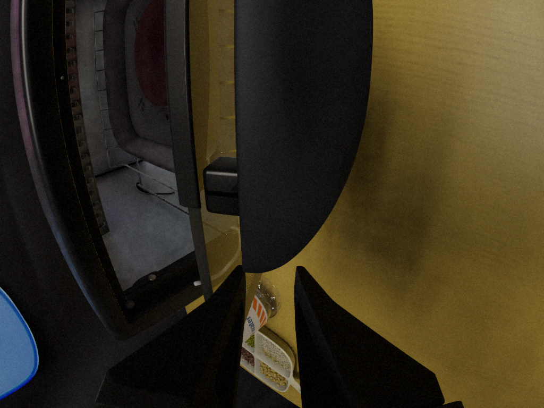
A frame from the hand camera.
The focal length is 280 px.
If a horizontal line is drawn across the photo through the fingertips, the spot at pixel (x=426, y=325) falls below it.
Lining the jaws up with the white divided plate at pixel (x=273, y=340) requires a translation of 0 cm to the right and 26 cm down.
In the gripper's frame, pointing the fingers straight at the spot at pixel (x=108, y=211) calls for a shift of 16 cm to the left and 4 cm down.
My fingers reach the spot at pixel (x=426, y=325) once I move 14 cm to the right, 12 cm down and 5 cm forward.
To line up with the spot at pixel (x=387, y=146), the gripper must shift right.
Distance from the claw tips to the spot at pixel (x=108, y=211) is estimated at 20 cm.
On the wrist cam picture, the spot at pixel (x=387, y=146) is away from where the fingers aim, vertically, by 3 cm up.
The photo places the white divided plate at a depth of 37 cm.
